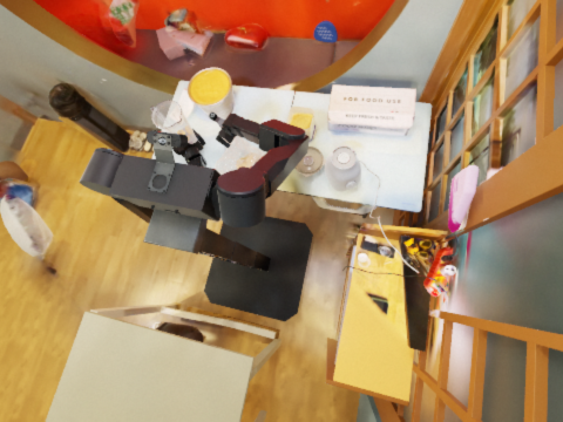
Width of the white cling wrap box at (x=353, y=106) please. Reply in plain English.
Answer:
It's about 0.20 m across.
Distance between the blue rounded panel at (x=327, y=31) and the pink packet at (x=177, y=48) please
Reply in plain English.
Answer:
It comes to 1.14 m.
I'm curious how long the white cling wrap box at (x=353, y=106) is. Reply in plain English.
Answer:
It measures roughly 0.34 m.
